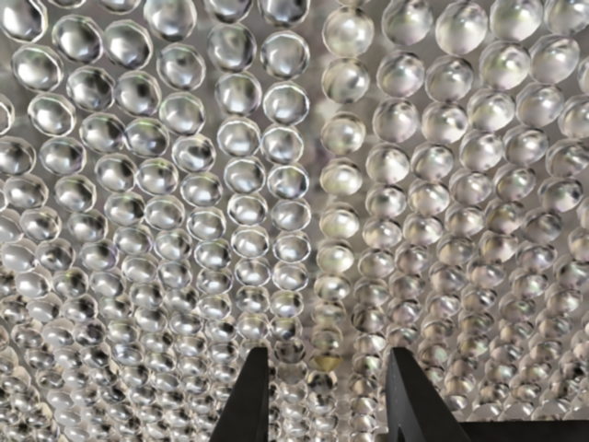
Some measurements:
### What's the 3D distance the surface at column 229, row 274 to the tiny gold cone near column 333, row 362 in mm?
31

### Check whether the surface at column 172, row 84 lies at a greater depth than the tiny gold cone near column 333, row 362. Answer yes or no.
no

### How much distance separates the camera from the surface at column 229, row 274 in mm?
102

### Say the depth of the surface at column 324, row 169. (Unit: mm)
87

